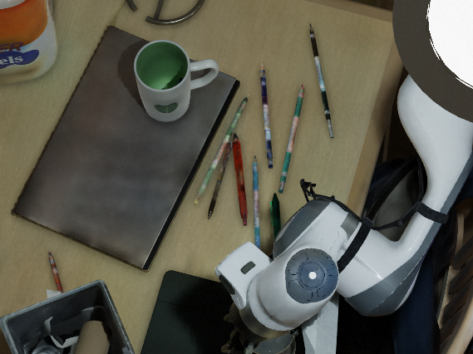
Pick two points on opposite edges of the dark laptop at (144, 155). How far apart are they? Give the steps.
Physical size ~ 23.2 cm
Edge pixels: (62, 115), (193, 180)
Size in the image = sqrt((193 - 62)**2 + (180 - 115)**2) = 146 px
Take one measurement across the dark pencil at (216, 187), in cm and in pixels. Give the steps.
Physical size ~ 13.2 cm
Edge pixels: (208, 219), (230, 141)
Size in the image = sqrt((230 - 208)**2 + (219 - 141)**2) = 81 px
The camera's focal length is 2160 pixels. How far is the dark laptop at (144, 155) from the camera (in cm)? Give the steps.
Depth = focal length * physical size / size in the image = 2160 * 23.2 / 146 = 343.2 cm
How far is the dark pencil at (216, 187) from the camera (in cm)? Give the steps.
Depth = focal length * physical size / size in the image = 2160 * 13.2 / 81 = 352.0 cm
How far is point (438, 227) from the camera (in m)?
2.827
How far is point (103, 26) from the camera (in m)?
3.475
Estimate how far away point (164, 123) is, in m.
3.395
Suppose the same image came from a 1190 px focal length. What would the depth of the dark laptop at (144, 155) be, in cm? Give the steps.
Depth = focal length * physical size / size in the image = 1190 * 23.2 / 146 = 189.1 cm
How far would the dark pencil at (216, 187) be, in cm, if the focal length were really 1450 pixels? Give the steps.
Depth = focal length * physical size / size in the image = 1450 * 13.2 / 81 = 236.3 cm
